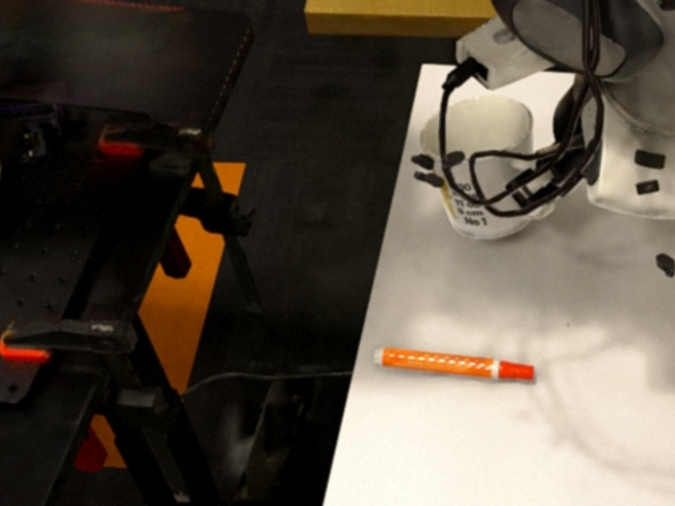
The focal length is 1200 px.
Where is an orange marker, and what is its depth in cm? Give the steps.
Pixel: (411, 357)
Edges: (375, 355), (499, 369)
Span in the image = sqrt((499 - 375)^2 + (369 - 355)^2) = 125 px
Actual span ≈ 10.3 cm
Depth = focal length * actual span / span in the image = 1200 * 10.3 / 125 = 98.9 cm
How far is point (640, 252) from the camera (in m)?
1.053
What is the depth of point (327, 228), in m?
2.021
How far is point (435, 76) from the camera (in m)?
1.188
